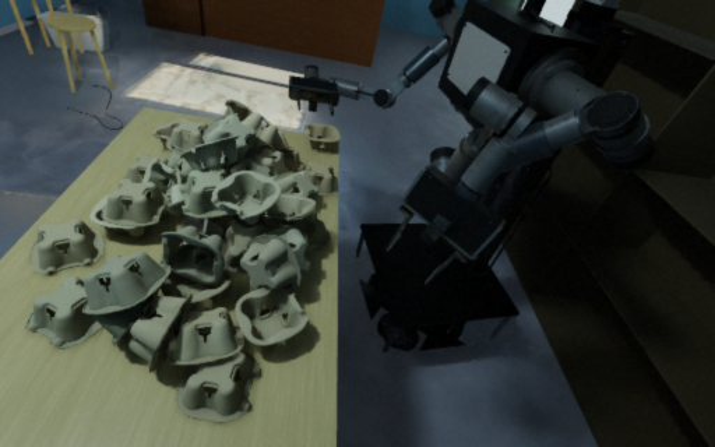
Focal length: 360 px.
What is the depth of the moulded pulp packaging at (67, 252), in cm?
63.8
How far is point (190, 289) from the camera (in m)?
0.65
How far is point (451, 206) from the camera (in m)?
0.60
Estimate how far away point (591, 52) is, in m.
0.77
